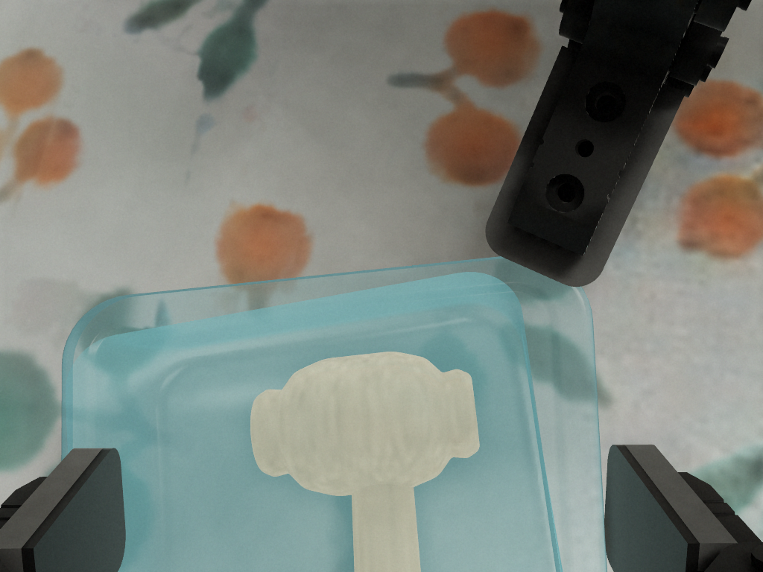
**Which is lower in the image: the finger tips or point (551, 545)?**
point (551, 545)

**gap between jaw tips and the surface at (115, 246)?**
4.5 in

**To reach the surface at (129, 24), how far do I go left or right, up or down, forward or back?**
2.8 in left, 3.6 in up, 4.5 in forward

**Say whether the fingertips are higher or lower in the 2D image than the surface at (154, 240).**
lower

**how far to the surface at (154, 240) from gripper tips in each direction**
2.3 in left, 1.3 in up, 3.3 in forward

